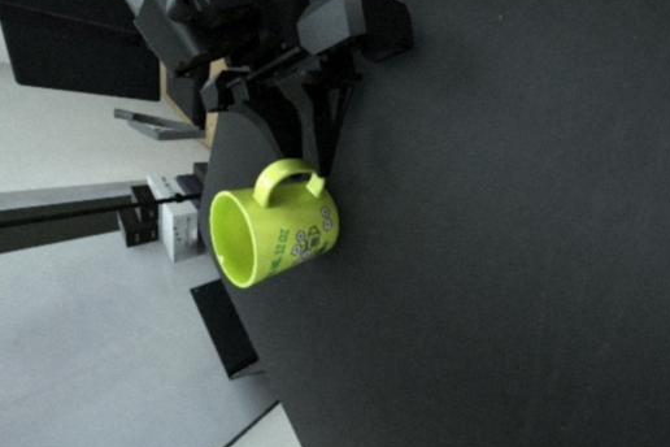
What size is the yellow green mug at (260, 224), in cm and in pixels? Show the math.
True size ~ 12.4 cm
Edge pixels: (214, 245), (329, 194)
Apparent size = sqrt((329 - 214)**2 + (245 - 194)**2) = 126 px
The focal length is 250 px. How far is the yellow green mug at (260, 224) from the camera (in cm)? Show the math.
Distance from the camera = focal length * true size / apparent size = 250 * 12.4 / 126 = 24.6 cm
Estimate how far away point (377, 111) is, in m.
0.214
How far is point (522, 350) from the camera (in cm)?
16.6
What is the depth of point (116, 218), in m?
1.475
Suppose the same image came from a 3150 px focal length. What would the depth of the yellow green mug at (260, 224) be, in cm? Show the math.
Distance from the camera = focal length * true size / apparent size = 3150 * 12.4 / 126 = 310.0 cm
